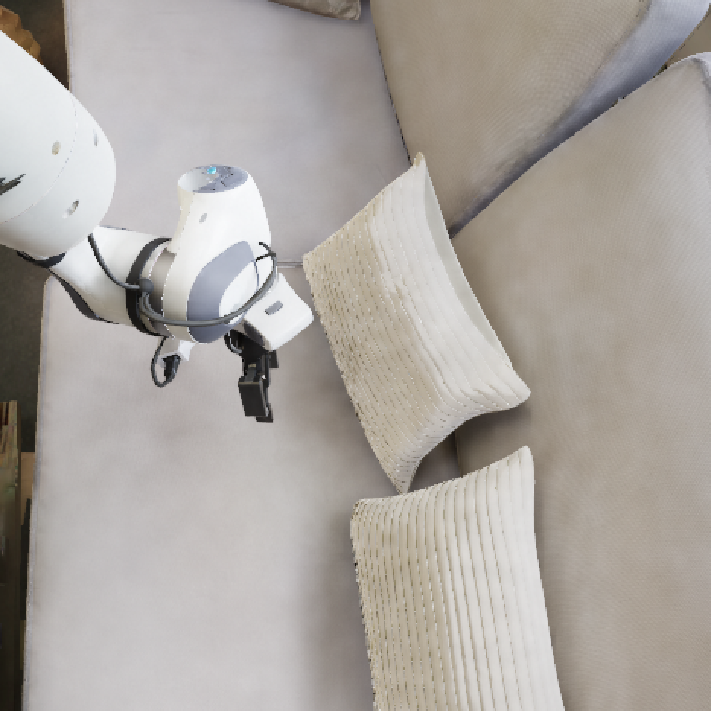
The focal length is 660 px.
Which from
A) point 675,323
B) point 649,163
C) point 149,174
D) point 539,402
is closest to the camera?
point 675,323

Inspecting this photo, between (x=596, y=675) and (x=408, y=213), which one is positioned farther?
(x=408, y=213)

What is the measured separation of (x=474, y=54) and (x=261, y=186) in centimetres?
39.6

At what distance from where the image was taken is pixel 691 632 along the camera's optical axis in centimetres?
67.4

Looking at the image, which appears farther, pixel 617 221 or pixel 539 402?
pixel 539 402

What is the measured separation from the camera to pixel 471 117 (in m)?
1.011

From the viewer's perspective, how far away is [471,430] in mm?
970

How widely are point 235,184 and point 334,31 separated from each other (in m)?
0.855

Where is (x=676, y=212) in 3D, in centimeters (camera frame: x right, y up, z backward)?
(33.8, 15.4, -75.2)

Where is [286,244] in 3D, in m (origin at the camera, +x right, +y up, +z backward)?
(-0.121, 0.191, -1.128)

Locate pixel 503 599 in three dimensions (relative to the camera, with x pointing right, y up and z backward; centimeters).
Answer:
(15.3, -25.8, -73.1)

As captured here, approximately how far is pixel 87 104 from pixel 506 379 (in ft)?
2.855

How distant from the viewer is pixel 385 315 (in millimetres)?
887

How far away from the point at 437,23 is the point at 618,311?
580mm

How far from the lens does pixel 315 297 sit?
1.018 meters

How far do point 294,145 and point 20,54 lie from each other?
0.869 m

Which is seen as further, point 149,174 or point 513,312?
point 149,174

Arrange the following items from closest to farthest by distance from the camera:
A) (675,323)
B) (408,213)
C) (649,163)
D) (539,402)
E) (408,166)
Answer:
(675,323) < (649,163) < (539,402) < (408,213) < (408,166)

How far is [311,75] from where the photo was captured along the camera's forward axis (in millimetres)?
1274

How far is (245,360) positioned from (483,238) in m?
0.414

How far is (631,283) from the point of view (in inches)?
30.49

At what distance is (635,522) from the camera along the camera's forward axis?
0.732 metres

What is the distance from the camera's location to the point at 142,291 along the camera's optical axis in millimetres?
591
